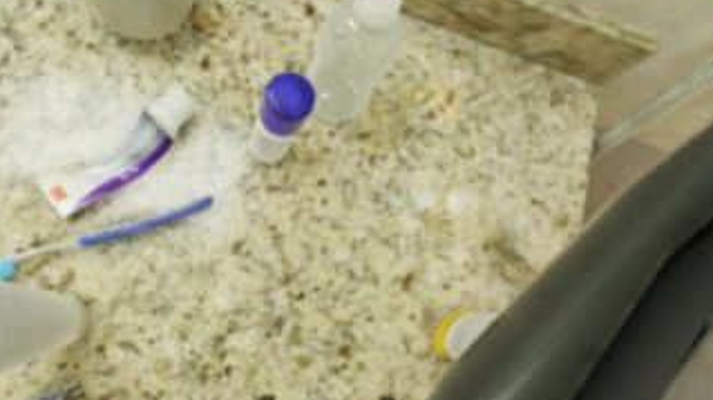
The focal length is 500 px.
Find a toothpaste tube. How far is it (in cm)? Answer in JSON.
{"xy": [141, 146], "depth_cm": 41.3}
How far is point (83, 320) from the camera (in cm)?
37.6
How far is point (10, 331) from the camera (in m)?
0.271
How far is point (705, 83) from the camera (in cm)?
40.1
